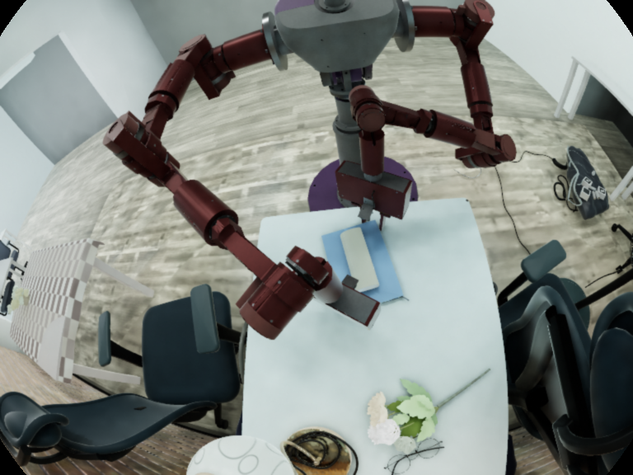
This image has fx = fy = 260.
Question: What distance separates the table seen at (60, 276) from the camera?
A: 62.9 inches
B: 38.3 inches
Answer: B: 38.3 inches

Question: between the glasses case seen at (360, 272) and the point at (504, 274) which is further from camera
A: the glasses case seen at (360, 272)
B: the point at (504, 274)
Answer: B: the point at (504, 274)

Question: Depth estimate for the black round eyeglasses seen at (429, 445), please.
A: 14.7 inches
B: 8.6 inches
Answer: A: 14.7 inches

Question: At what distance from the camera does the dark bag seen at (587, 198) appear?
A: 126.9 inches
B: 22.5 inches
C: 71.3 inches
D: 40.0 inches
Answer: D: 40.0 inches

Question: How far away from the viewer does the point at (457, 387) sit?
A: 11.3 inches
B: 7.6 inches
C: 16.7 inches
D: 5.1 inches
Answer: C: 16.7 inches

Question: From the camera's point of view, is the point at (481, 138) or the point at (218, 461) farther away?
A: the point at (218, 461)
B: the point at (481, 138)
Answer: B: the point at (481, 138)

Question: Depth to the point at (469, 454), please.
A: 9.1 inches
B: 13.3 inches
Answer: B: 13.3 inches

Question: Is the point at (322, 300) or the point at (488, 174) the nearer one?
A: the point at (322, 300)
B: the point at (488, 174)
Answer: A: the point at (322, 300)

